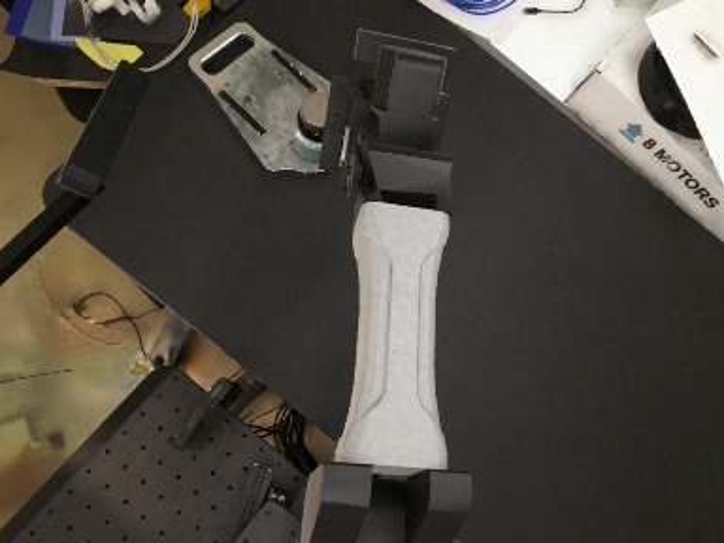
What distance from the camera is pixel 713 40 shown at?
910 millimetres

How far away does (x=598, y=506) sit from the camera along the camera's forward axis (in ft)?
2.899

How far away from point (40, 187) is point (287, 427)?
90.8 centimetres

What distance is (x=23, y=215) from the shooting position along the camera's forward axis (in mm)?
1577

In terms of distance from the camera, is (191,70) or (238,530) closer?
(238,530)

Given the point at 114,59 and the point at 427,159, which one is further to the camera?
the point at 114,59

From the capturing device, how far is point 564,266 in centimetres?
97.2

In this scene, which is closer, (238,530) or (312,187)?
(238,530)

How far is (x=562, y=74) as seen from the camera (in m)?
1.098

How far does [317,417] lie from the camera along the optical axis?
852mm

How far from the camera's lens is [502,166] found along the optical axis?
0.999m

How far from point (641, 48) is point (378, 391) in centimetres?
91.9

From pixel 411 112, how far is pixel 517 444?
607 millimetres

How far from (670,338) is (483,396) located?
0.352 metres

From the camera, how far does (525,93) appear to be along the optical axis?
1.043 m

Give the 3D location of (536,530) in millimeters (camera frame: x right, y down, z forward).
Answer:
(259, 385, 861)

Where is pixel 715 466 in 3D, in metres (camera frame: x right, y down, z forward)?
(0.575, 0.317, 0.928)

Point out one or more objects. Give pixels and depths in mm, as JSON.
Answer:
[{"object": "silver metal plate", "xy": [249, 91], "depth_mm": 937}]
